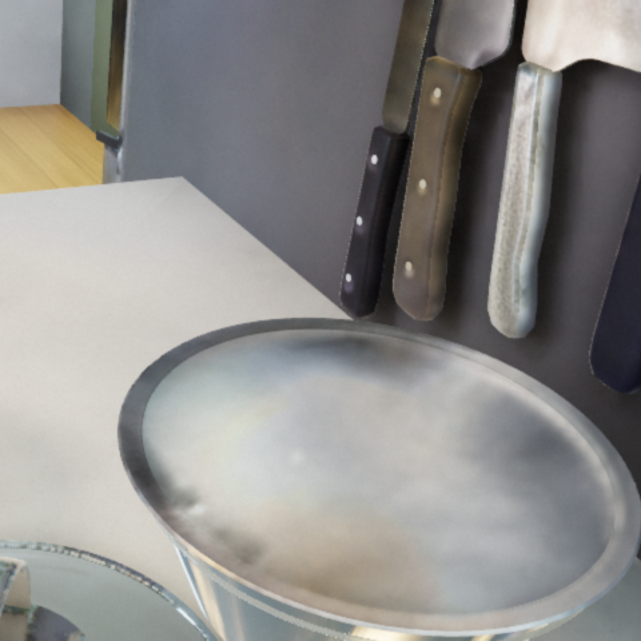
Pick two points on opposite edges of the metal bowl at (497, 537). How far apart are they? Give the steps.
True size ≈ 18.4 cm
Edges: (120, 411), (640, 542)
Apparent size = √((640 − 120)² + (542 − 411)²) = 536 px
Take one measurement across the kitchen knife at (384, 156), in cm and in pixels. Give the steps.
True size ≈ 2.1 cm
Edges: (367, 153), (405, 161)
Apparent size = √((405 − 367)² + (161 − 153)²) = 39 px
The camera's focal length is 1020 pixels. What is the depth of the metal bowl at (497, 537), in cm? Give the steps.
Depth = focal length × true size ÷ apparent size = 1020 × 18.4 ÷ 536 = 35.0 cm
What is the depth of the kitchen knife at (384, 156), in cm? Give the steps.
Depth = focal length × true size ÷ apparent size = 1020 × 2.1 ÷ 39 = 54.9 cm
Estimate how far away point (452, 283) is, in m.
0.53
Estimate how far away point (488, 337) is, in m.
0.52
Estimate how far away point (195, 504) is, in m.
0.33
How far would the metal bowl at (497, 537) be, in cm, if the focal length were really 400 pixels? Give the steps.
Depth = focal length × true size ÷ apparent size = 400 × 18.4 ÷ 536 = 13.7 cm
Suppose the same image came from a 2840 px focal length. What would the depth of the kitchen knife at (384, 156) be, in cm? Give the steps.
Depth = focal length × true size ÷ apparent size = 2840 × 2.1 ÷ 39 = 152.9 cm
